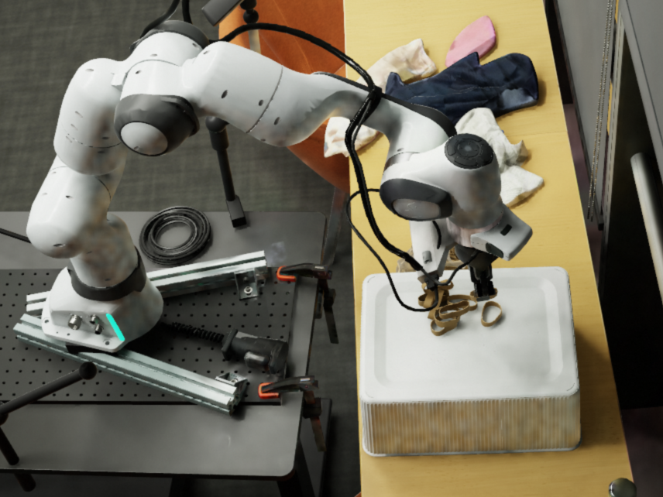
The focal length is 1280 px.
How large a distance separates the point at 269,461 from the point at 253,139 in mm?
1728

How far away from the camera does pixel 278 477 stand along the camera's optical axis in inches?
86.53

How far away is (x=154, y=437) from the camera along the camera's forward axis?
7.465 feet

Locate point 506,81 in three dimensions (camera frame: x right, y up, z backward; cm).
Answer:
(37.2, 35.4, -271.1)

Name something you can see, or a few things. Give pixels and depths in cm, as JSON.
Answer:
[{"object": "black cylinder", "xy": [255, 355], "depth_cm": 229.8}]

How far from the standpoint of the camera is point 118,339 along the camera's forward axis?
2.32 metres

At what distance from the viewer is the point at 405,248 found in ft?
8.23

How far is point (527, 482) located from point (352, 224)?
1.950 ft

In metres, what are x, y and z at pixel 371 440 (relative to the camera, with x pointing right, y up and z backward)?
(0.068, -0.329, -2.194)

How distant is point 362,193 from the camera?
73.80 inches

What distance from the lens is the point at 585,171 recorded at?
138.89 inches

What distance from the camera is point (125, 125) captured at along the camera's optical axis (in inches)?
70.73

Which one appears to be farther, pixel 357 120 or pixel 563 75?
pixel 563 75

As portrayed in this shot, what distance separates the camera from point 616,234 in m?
2.54

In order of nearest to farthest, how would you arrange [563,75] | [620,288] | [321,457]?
[620,288] < [321,457] < [563,75]

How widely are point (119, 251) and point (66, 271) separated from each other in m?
0.20

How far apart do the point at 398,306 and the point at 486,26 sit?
2.959ft

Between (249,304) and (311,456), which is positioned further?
(311,456)
